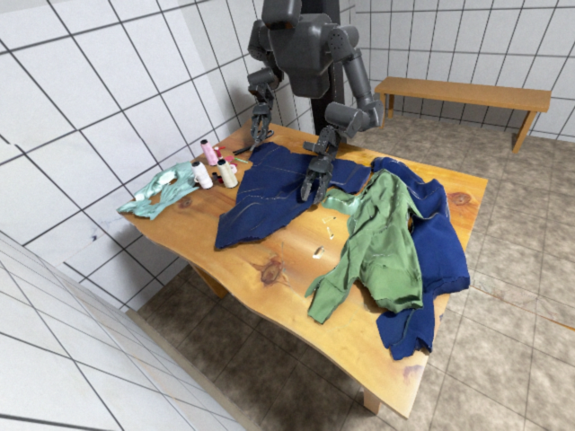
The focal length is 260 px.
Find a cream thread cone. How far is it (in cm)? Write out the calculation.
Position in the image: (229, 182)
Edge pixels: (219, 159), (233, 187)
Size in pixels = sqrt((233 - 219)^2 + (187 - 159)^2) = 31 px
Real size ≈ 13.1 cm
Depth = focal length * real size / size in pixels = 260 * 13.1 / 31 = 109.9 cm
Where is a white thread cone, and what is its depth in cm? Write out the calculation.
Position in the image: (198, 166)
Edge pixels: (194, 162), (207, 189)
Size in pixels = sqrt((207 - 194)^2 + (189 - 162)^2) = 30 px
Real size ≈ 12.9 cm
Depth = focal length * real size / size in pixels = 260 * 12.9 / 30 = 111.8 cm
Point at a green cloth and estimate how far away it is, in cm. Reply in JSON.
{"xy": [389, 200], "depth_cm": 96.4}
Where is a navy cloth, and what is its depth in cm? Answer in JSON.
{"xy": [437, 264], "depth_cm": 75.3}
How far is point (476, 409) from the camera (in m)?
1.19
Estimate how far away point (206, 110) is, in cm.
170.0
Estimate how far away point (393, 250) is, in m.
0.80
